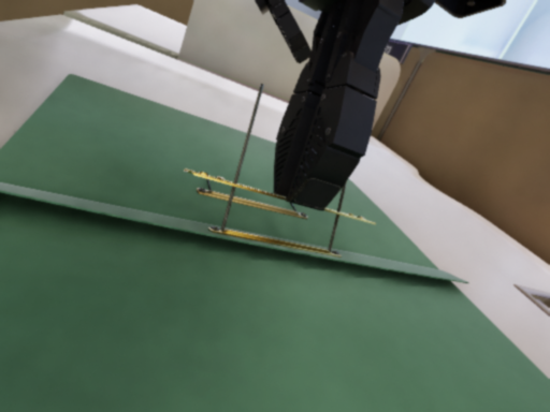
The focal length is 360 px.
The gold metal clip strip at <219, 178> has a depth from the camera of 0.217 metres.
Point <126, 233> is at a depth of 0.199 metres.
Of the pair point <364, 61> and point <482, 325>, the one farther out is point <482, 325>.
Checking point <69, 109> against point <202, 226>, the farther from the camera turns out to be point <69, 109>.
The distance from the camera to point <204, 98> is 0.591 metres.
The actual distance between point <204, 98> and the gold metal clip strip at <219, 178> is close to 0.414 metres.
